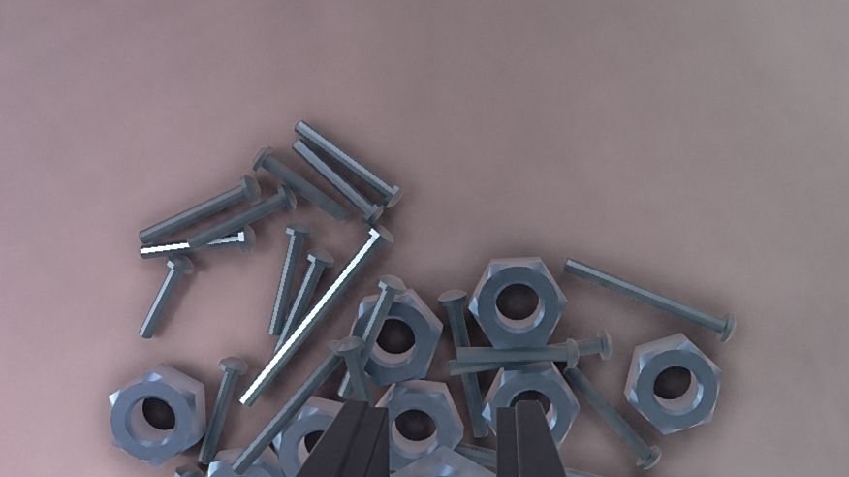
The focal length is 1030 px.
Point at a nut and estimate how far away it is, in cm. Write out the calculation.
Pixel: (517, 271)
Endpoints: (490, 261), (545, 346)
Span in the image = sqrt((545 - 490)**2 + (346 - 261)**2) = 101 px
Actual span ~ 2.1 cm
Depth = focal length * actual span / span in the image = 1030 * 2.1 / 101 = 21.4 cm
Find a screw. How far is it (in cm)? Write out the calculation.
Pixel: (150, 322)
Endpoints: (143, 338), (184, 256)
Span in the image = sqrt((184 - 143)**2 + (338 - 256)**2) = 92 px
Actual span ~ 2.0 cm
Depth = focal length * actual span / span in the image = 1030 * 2.0 / 92 = 22.4 cm
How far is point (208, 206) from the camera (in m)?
0.215
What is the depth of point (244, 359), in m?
0.222
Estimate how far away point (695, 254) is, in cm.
22.1
